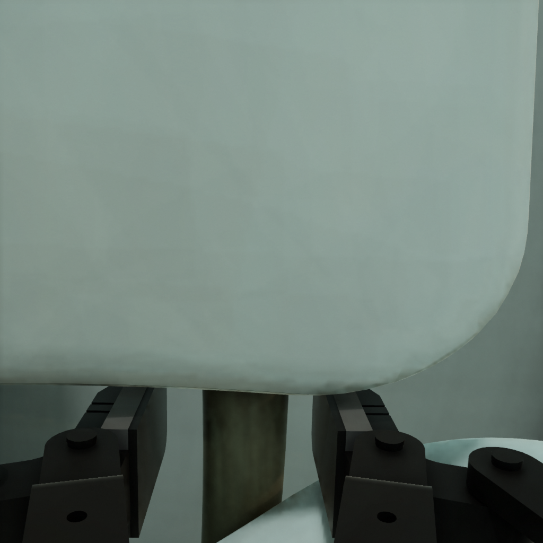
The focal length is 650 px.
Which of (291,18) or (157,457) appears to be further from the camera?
(157,457)

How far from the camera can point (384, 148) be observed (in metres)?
0.12

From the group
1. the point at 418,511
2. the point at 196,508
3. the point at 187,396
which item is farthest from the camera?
the point at 196,508

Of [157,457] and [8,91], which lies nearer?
[8,91]

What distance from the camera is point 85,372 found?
11.4 cm

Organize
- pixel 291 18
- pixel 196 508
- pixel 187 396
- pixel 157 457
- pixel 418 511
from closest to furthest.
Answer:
pixel 418 511 < pixel 291 18 < pixel 157 457 < pixel 187 396 < pixel 196 508

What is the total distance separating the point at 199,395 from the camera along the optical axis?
545 millimetres

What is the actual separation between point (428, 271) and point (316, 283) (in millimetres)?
21

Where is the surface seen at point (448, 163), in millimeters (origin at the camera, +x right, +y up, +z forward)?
(32, 19, 117)

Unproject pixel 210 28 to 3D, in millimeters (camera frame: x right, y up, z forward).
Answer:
(-10, 40, 106)

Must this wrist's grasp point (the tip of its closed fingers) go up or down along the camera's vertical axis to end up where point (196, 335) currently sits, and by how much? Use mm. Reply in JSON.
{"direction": "up", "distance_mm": 22}

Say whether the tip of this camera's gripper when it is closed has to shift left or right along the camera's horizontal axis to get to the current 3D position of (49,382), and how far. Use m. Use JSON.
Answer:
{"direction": "left", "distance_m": 0.032}

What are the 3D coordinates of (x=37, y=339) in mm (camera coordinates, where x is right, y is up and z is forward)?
(-40, -12, 110)

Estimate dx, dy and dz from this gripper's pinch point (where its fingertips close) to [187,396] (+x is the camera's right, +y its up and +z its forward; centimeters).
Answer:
(-6.3, -7.2, 39.4)

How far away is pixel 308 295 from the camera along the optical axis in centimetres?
11.9

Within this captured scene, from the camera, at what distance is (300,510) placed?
0.497 feet

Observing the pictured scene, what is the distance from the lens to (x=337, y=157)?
11.4 cm

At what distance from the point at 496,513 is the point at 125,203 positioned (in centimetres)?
7.8

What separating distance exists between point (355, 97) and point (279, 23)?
18 mm

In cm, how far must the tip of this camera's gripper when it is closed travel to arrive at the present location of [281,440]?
1.4

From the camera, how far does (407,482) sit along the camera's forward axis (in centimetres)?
10.0

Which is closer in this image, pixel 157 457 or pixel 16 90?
pixel 16 90

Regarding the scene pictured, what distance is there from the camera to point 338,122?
11.3 cm

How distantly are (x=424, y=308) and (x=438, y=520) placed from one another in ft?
0.12

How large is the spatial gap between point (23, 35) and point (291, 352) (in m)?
0.07

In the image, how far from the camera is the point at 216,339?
118mm
